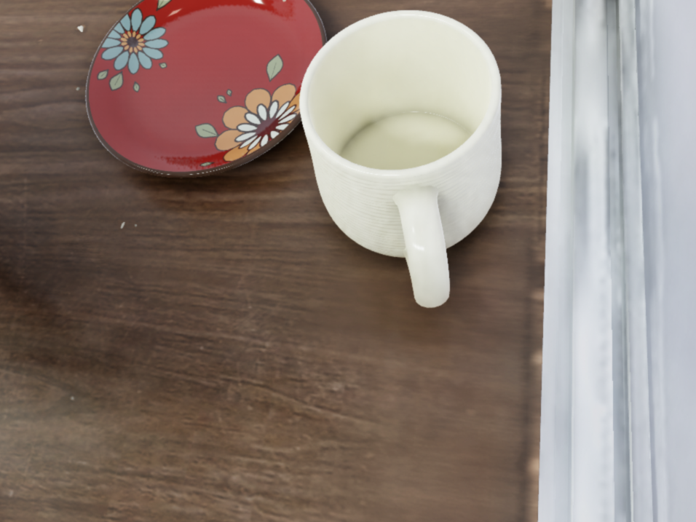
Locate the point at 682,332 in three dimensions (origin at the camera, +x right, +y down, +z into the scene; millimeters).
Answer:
(167, 36, 287)

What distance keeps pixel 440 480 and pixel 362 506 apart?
40 mm

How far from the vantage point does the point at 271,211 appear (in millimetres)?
349

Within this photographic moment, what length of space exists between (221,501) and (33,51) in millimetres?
351

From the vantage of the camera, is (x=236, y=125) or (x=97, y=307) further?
(x=236, y=125)

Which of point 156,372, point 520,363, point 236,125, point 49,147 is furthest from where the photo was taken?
point 49,147

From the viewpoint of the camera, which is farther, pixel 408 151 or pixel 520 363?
pixel 408 151

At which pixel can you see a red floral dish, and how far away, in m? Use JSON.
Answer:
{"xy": [213, 73], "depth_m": 0.385}

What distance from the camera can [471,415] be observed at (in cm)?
28.6

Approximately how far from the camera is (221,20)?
0.401 m

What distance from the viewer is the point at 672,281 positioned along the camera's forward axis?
0.308 meters

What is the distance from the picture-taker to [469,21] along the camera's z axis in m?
0.378

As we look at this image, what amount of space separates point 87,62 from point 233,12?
0.112m

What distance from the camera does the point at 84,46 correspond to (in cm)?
42.5

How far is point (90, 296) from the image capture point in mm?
347

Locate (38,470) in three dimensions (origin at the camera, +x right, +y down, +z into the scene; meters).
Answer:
(-0.167, 0.113, 0.311)

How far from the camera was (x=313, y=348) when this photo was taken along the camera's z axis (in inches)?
12.30

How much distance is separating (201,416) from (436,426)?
124 millimetres

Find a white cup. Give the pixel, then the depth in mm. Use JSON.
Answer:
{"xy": [402, 183], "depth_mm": 249}
